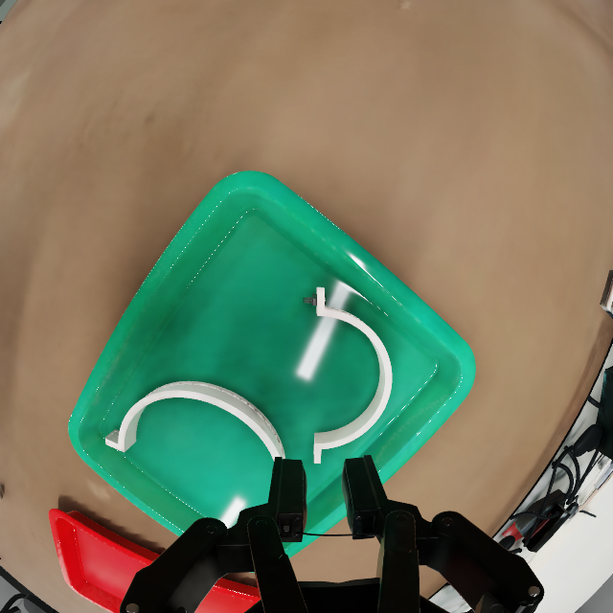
How far is the large white pipe clamp seen at column 221, row 397 to the surface at column 355, row 256? Tell me briefly.
Best guess: 15.6 cm.

How far is the surface at column 16, row 308 to the surface at column 159, row 577? Tell me briefly.
Best guess: 36.6 cm.

How far is the surface at column 282, row 60 to the surface at column 423, row 78? Tell me briefly.
Best guess: 14.0 cm.

How far is the surface at column 223, row 273 to the surface at column 171, row 485? Tell me briefly.
Best guess: 22.9 cm.

In this picture, how far from the camera is the large white pipe clamp seen at column 221, row 397? Tell me briefly.
Close to 24.7 cm.

Check whether the distance from the camera to the surface at column 171, row 485 is below 10 cm. True or false?
False

